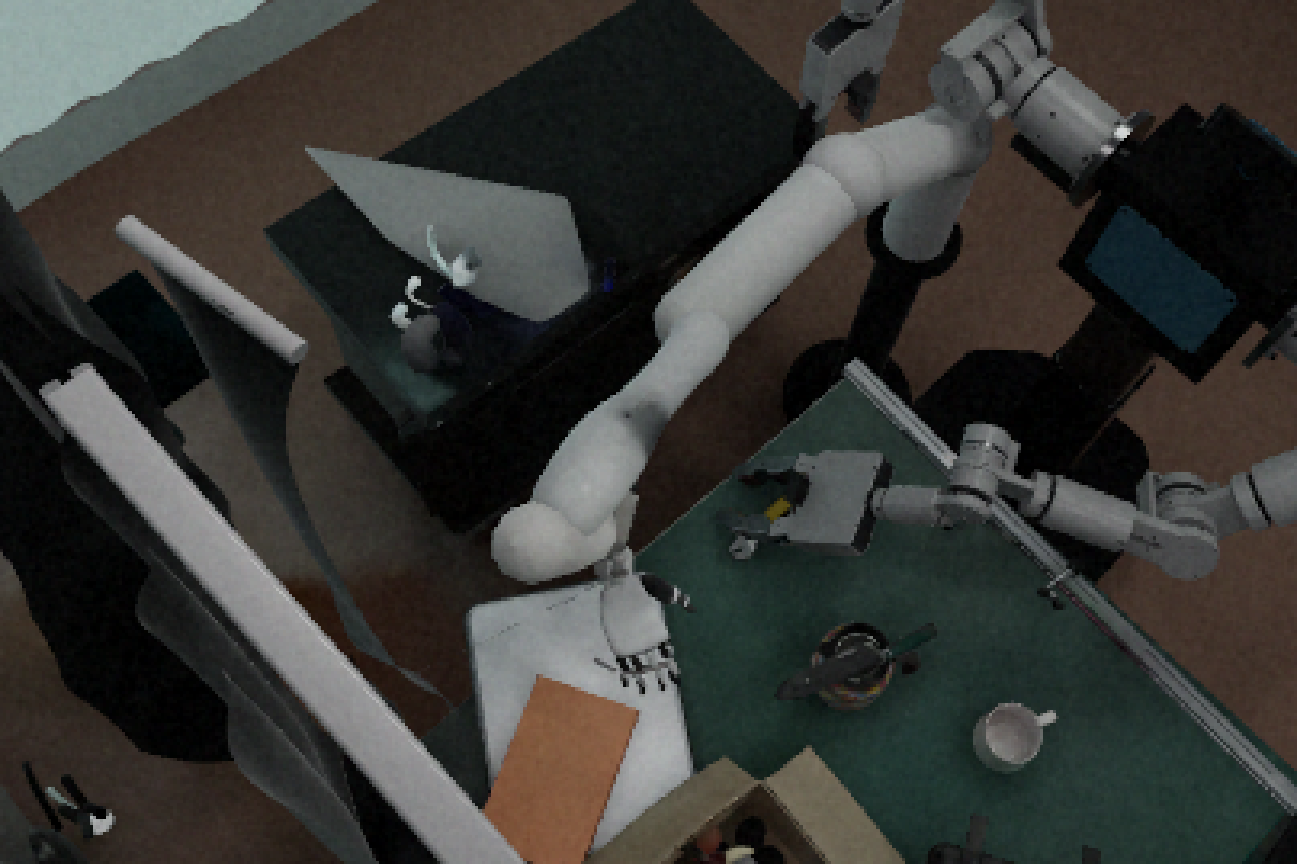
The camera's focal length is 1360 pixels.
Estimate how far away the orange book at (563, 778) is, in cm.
193.1
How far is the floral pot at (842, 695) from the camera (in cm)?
201.3
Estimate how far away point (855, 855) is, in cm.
189.1
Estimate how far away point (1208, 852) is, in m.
2.055
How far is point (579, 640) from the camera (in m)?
2.043
